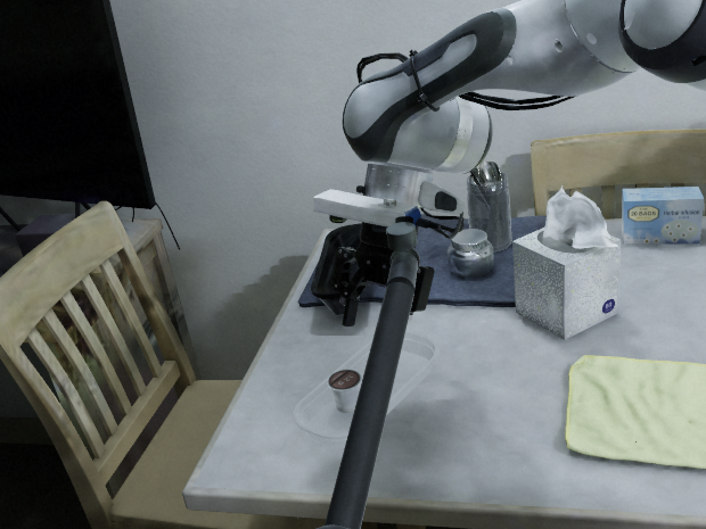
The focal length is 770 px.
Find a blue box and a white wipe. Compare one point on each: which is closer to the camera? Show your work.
Blue box: at (647, 224), depth ≈ 136.0 cm
White wipe: at (561, 213), depth ≈ 115.4 cm
Compare the depths: 115.4 < 136.0
Answer: white wipe
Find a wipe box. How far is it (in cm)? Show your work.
Position in the image: (580, 294)
Opposite edges: (514, 282), (619, 285)
Apparent span = √((619 − 514)² + (285 − 282)²) = 105 px
Physical span ≈ 15.5 cm
Distance = focal length × physical span ÷ apparent span = 770 × 15.5 ÷ 105 = 113.7 cm
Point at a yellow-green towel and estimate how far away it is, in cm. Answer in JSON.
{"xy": [658, 424], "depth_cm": 96.1}
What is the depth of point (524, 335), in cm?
118.7
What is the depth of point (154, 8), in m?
1.61
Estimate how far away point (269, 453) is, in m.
1.03
